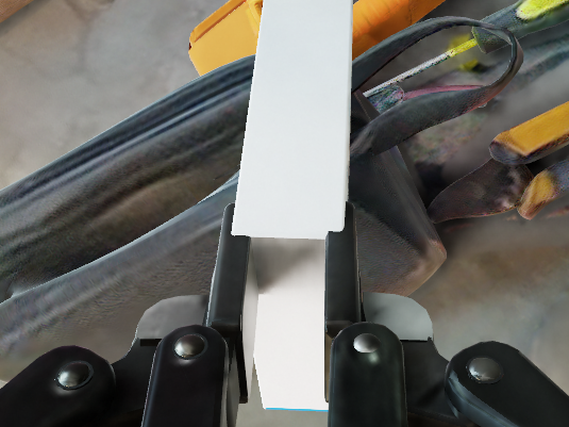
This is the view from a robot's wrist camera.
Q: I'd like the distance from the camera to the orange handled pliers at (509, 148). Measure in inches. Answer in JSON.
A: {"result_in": 18.0}
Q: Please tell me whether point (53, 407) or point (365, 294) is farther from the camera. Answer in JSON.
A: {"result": "point (365, 294)"}
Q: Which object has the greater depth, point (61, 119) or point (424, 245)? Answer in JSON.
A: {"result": "point (61, 119)"}
